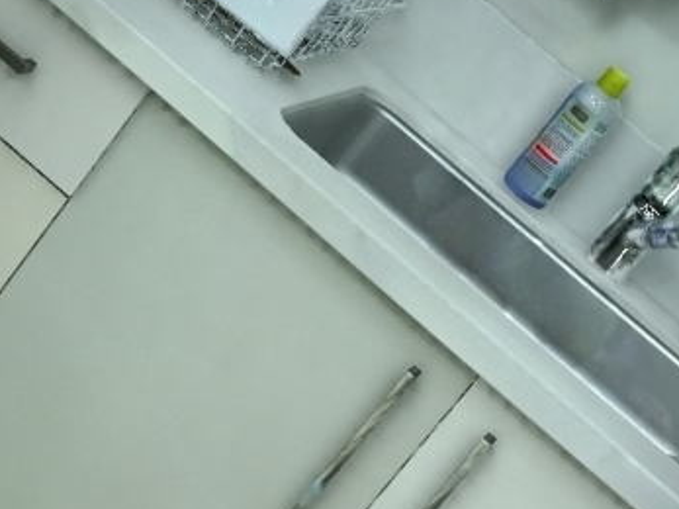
From this vantage point, how far off is the bottle near [556, 155]? Answer in m. Return JSON.
Answer: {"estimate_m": 2.82}
I'd like the distance from the camera to the surface at [413, 361]. Answer in m. Return JSON.
Answer: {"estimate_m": 2.36}
Distance of the surface at [137, 372] from the lens? Answer in m. Return JSON.
Answer: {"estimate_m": 2.45}
Camera-to-surface at [132, 394] range? Answer in m. Return JSON.
Answer: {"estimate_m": 2.45}
